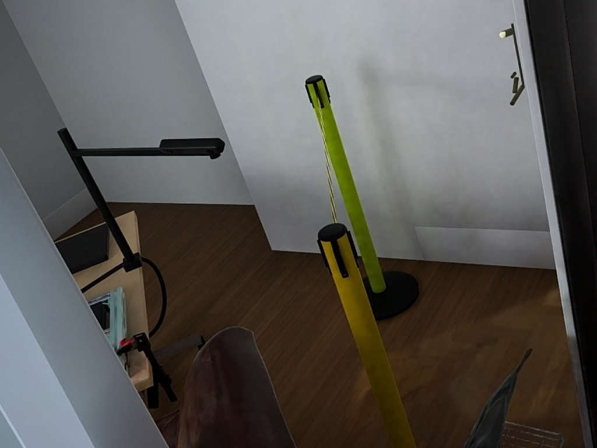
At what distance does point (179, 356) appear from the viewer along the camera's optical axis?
3.170m

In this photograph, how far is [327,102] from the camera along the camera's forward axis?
263.4cm

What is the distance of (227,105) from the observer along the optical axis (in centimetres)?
331.9

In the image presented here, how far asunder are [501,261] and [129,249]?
1580 millimetres

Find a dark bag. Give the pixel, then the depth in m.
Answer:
[487,436], 1.284 m

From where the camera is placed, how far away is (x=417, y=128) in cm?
283.5

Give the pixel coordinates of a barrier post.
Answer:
(365, 338)

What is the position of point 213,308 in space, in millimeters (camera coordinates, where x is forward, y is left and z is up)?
(3431, 423, -417)

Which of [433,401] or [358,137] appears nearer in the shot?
[433,401]

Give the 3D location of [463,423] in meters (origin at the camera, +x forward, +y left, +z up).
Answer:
(2.326, -0.555, -0.670)

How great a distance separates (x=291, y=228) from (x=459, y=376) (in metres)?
1.331

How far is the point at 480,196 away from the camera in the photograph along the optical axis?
9.390ft

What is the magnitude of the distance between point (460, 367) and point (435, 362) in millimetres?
100

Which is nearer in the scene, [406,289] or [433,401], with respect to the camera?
[433,401]

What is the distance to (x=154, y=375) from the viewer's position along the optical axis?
191.8 centimetres

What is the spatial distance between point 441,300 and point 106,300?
4.664 feet

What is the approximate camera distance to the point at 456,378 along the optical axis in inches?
98.94

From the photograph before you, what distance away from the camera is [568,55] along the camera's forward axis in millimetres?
1368

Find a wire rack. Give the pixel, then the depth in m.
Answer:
(562, 440), 1.656 m
